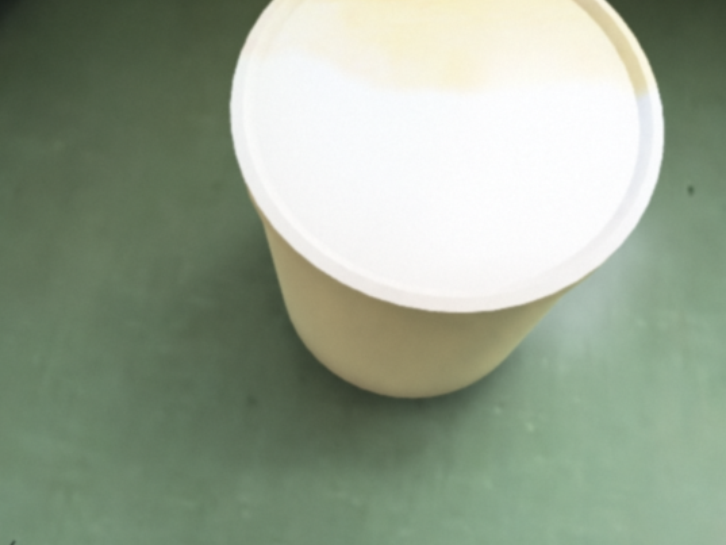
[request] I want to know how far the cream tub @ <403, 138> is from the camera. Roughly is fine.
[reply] 5 in.
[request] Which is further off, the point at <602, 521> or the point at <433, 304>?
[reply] The point at <602, 521>.
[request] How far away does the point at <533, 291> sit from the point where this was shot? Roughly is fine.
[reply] 5 in.
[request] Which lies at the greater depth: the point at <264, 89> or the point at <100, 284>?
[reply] The point at <100, 284>.
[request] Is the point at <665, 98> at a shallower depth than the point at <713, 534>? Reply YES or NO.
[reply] NO.
